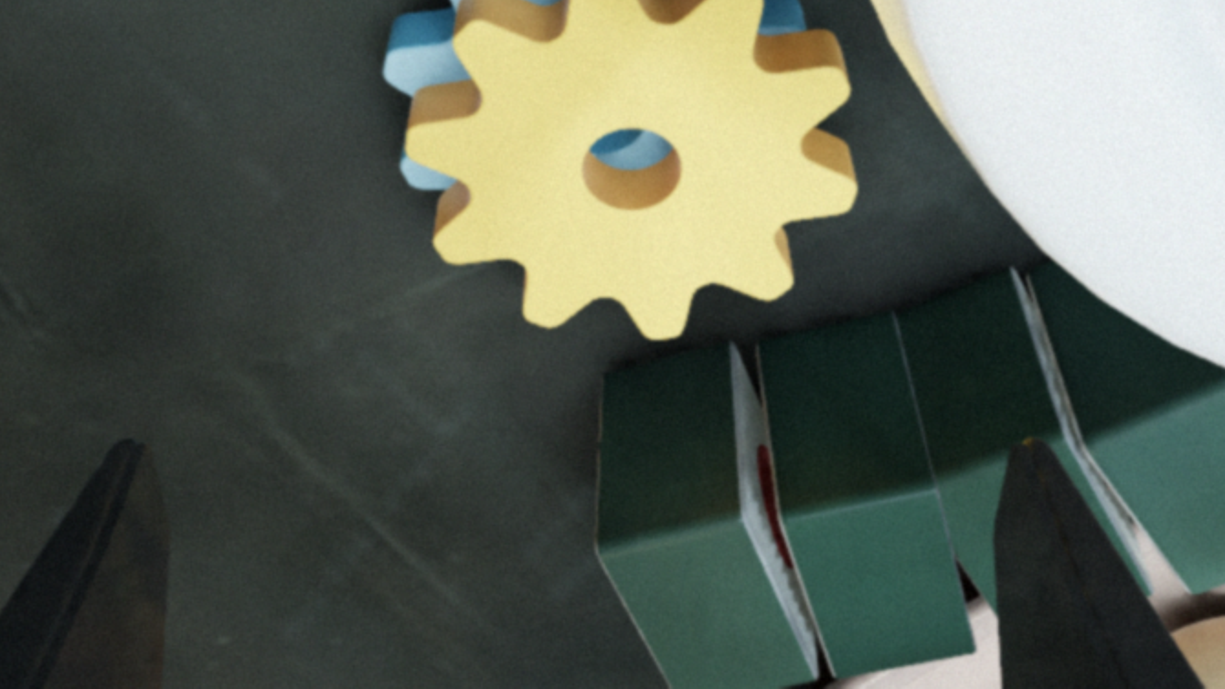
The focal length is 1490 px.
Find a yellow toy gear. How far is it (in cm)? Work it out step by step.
Position in the image: (659, 220)
Opposite edges: (411, 108), (851, 160)
Span in pixels = √((851 − 411)² + (160 − 108)²) = 443 px
Real span ≈ 5.4 cm
Depth = focal length × real span ÷ span in pixels = 1490 × 5.4 ÷ 443 = 18.2 cm
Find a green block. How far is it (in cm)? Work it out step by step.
Position in the image: (893, 602)
Opposite edges: (815, 327), (897, 666)
Span in pixels = √((897 − 815)² + (666 − 327)²) = 349 px
Real span ≈ 5.0 cm
Depth = focal length × real span ÷ span in pixels = 1490 × 5.0 ÷ 349 = 21.3 cm
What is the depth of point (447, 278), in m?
0.216
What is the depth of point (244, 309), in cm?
22.0
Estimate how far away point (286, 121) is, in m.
0.199
